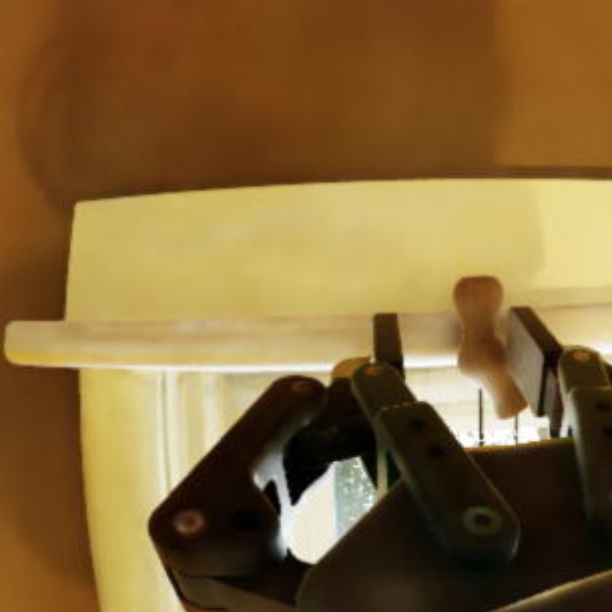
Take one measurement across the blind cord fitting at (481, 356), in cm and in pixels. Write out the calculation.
True size ≈ 1.8 cm
Endpoints: (455, 362), (505, 351)
Size in pixels = sqrt((505 - 455)^2 + (362 - 351)^2) = 51 px
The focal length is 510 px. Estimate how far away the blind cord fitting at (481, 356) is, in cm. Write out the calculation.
Distance = focal length * true size / size in pixels = 510 * 1.8 / 51 = 18.0 cm
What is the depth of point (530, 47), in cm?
26.0
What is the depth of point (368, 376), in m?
0.121
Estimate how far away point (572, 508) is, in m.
0.078
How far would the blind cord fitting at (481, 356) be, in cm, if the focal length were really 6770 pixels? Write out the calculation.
Distance = focal length * true size / size in pixels = 6770 * 1.8 / 51 = 238.9 cm
